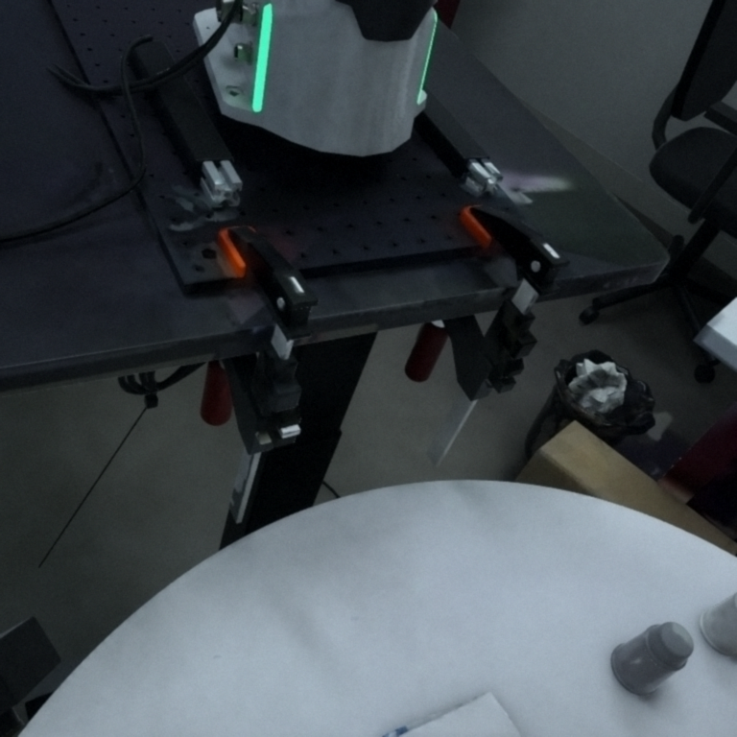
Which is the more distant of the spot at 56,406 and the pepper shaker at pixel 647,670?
the spot at 56,406
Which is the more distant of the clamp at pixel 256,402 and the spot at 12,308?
the clamp at pixel 256,402
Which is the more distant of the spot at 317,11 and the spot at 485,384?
the spot at 485,384
